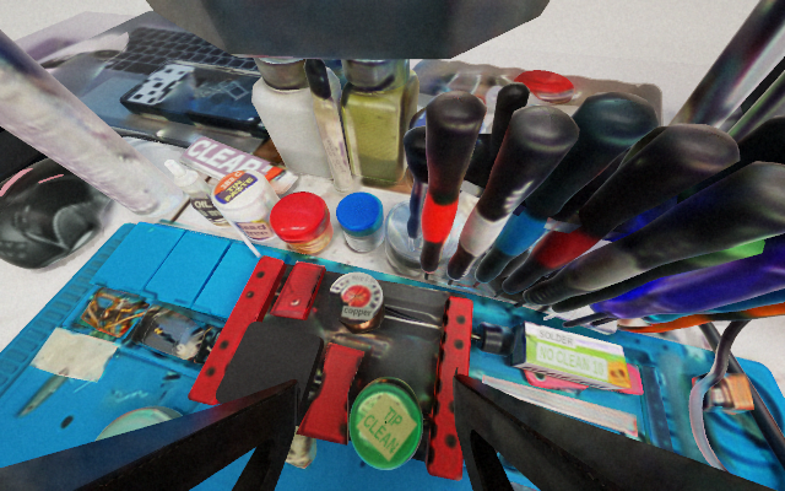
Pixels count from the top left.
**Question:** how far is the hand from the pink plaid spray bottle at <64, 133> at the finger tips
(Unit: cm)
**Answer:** 22.2 cm.

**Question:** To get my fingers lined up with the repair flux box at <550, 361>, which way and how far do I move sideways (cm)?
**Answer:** Right: 8.4 cm.

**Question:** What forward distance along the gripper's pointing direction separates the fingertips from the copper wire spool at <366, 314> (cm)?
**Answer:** 2.7 cm.

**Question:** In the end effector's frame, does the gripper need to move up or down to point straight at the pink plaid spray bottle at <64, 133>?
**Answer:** Up.

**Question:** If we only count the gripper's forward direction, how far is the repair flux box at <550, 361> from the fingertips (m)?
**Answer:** 0.033 m.

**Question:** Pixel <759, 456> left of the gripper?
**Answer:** No.

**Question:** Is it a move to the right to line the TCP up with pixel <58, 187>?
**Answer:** No.

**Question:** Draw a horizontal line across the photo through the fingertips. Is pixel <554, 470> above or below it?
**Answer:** Below.

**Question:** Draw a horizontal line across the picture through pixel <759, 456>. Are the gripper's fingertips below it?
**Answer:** No.

